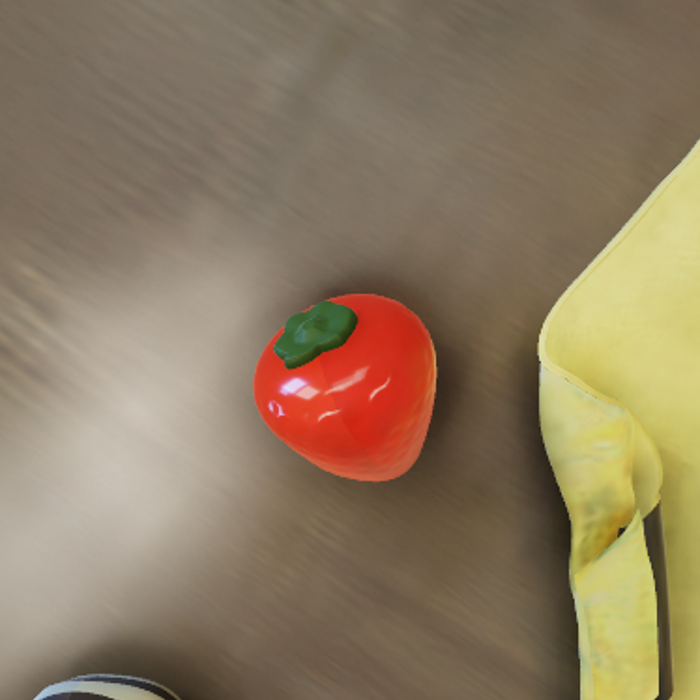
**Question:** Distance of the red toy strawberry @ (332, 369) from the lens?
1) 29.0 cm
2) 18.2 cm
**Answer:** 2)

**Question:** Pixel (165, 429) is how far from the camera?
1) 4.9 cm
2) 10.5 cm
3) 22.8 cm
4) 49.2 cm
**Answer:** 3)

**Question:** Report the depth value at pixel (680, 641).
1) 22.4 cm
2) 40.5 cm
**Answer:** 1)

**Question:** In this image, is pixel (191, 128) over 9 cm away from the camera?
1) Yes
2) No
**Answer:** 1)

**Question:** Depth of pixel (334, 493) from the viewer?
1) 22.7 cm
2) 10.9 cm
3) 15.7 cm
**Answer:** 1)

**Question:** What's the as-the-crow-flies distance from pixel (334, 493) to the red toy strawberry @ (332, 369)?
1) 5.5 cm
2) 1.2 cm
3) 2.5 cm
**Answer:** 1)

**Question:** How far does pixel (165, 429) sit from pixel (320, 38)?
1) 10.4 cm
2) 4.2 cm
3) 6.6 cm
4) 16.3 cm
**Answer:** 1)

